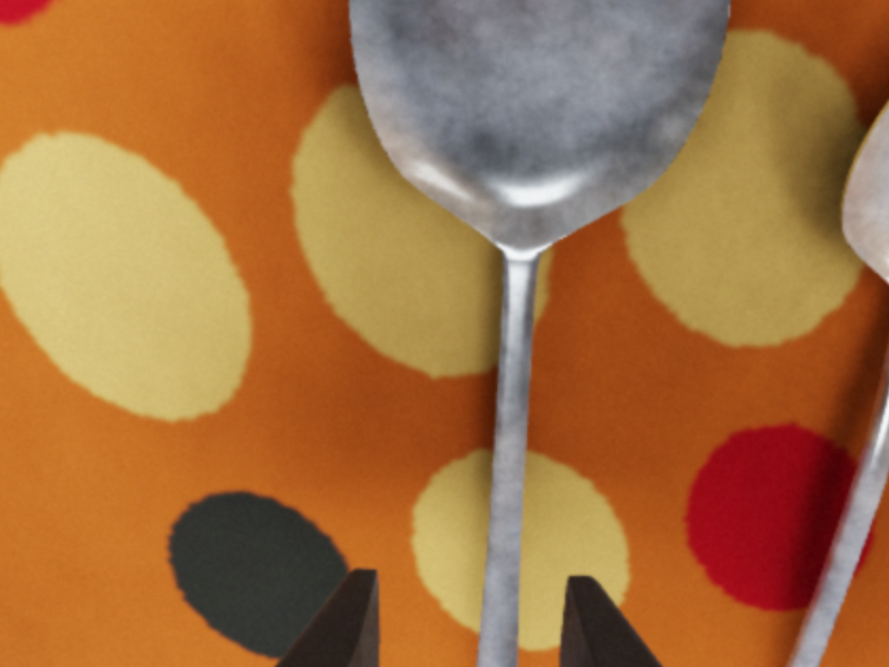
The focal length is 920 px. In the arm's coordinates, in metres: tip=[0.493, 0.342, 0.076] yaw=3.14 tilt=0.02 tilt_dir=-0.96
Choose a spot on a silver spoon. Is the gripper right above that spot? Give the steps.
Silver spoon: pixel (534, 60)
Going straight down, the gripper lands at: (475, 447)
Error right in the image: about 0.006 m
Error up in the image: about 0.058 m
Image right, in the arm's axes = (cos(yaw), sin(yaw)) = (cos(3.14), sin(3.14)) = (-1.000, 0.002)
Image up, in the arm's axes = (-sin(yaw), cos(yaw)) = (-0.002, -1.000)
Move = error right * image right + error up * image up = 0.006 * (-1.000, 0.002) + 0.058 * (-0.002, -1.000) = (-0.006, -0.058) m
New position = tip + move = (0.493, 0.342) + (-0.006, -0.058) = (0.487, 0.284) m
Distance to move = sqrt((-0.006)^2 + (-0.058)^2) = 0.058 m
Lined up (within 0.02 m)? 0.058 >= 0.02, so no
